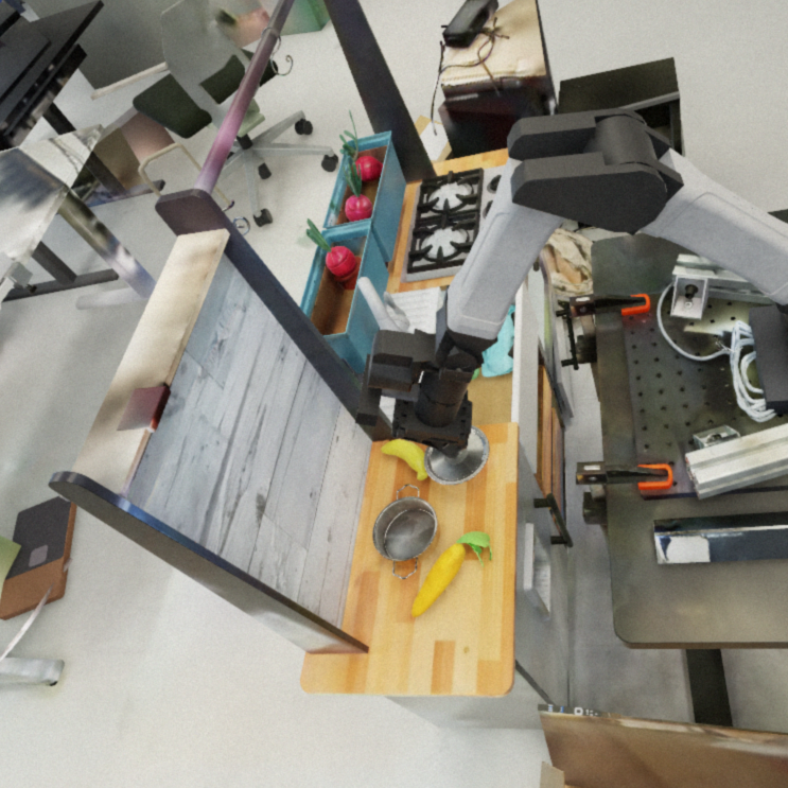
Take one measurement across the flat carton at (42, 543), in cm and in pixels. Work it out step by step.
Physical span ≈ 34.1 cm
Opposite edges: (29, 610), (51, 498)
Span in pixels = sqrt((51 - 29)^2 + (610 - 498)^2) = 114 px
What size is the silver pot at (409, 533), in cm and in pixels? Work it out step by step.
Physical span ≈ 9.8 cm
Opposite edges: (384, 557), (430, 504)
Span in pixels = sqrt((430 - 384)^2 + (557 - 504)^2) = 70 px
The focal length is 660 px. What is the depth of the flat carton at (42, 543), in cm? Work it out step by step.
Distance = focal length * physical span / span in pixels = 660 * 34.1 / 114 = 197.4 cm
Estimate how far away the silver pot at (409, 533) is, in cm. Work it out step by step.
Distance = focal length * physical span / span in pixels = 660 * 9.8 / 70 = 92.4 cm
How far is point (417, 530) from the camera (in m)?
0.978
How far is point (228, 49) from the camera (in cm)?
215.6
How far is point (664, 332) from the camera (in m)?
0.872
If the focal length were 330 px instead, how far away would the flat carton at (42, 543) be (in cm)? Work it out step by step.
Distance = focal length * physical span / span in pixels = 330 * 34.1 / 114 = 98.7 cm
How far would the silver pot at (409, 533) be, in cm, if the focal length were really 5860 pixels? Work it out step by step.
Distance = focal length * physical span / span in pixels = 5860 * 9.8 / 70 = 820.4 cm
